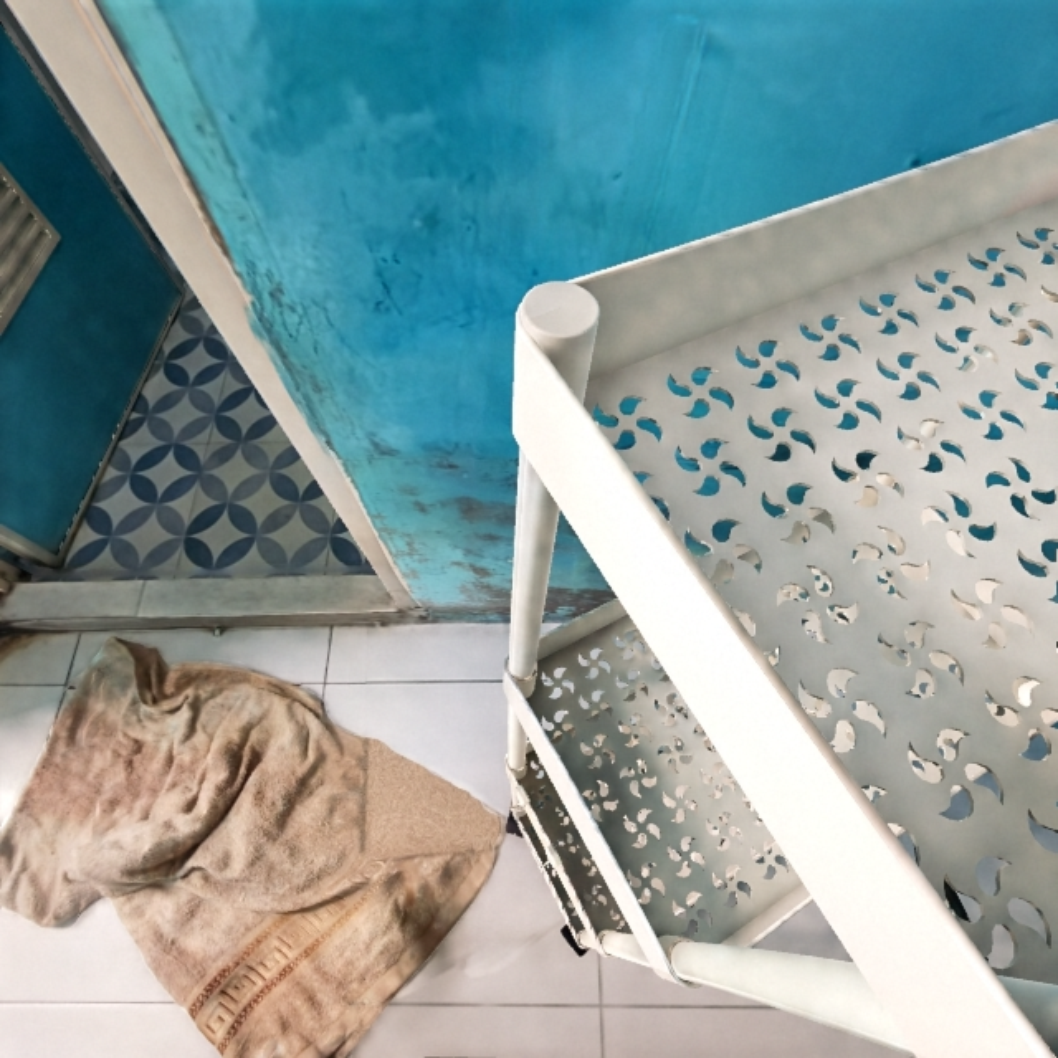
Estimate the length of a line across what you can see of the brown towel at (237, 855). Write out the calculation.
Real span ≈ 61.9 cm
Edges: (48, 734), (416, 970)
Apparent span = √((416 − 48)² + (970 − 734)²) = 437 px
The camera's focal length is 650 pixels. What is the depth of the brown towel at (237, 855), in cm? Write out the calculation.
Distance = focal length × real span / apparent span = 650 × 61.9 / 437 = 92.1 cm
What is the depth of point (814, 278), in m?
0.222
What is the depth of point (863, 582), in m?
0.179
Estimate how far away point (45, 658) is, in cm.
101.0
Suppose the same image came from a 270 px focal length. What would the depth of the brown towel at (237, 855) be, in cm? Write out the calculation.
Distance = focal length × real span / apparent span = 270 × 61.9 / 437 = 38.2 cm
